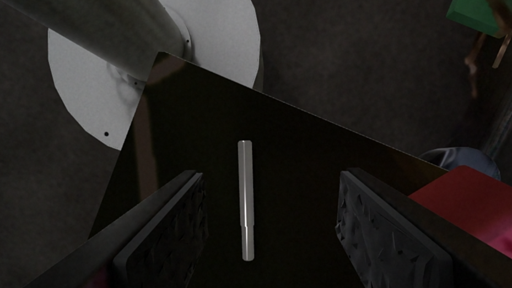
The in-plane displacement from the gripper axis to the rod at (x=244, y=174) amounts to 1.6cm left and 1.5cm down.
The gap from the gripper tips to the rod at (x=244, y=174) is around 10.1cm.
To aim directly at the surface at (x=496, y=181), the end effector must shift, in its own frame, down.
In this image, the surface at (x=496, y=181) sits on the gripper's right.
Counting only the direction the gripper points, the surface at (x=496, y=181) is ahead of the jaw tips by 10.0cm.
